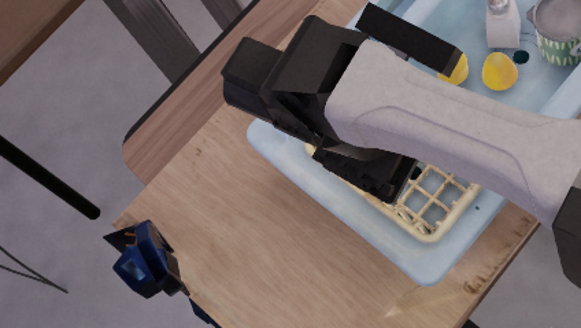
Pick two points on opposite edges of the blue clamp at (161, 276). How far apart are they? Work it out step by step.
Real size: about 5.3 cm
Opposite edges: (134, 290), (179, 268)
Size in pixels = sqrt((179 - 134)^2 + (290 - 268)^2) = 50 px
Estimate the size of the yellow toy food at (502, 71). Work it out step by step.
Real size: about 3.9 cm
Opposite edges: (482, 71), (517, 71)
Size in pixels = 517 - 482 = 35 px
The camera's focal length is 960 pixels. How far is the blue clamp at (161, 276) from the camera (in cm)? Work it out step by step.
Depth = focal length * real size / size in pixels = 960 * 5.3 / 50 = 101.8 cm
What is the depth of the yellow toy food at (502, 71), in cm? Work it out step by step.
Depth = focal length * real size / size in pixels = 960 * 3.9 / 35 = 107.0 cm
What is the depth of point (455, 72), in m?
1.037
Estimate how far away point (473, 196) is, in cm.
93.9
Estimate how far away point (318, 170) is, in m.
0.992
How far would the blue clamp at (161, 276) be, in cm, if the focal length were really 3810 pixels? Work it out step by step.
Depth = focal length * real size / size in pixels = 3810 * 5.3 / 50 = 403.9 cm
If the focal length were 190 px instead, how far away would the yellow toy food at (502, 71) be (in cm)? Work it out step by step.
Depth = focal length * real size / size in pixels = 190 * 3.9 / 35 = 21.2 cm
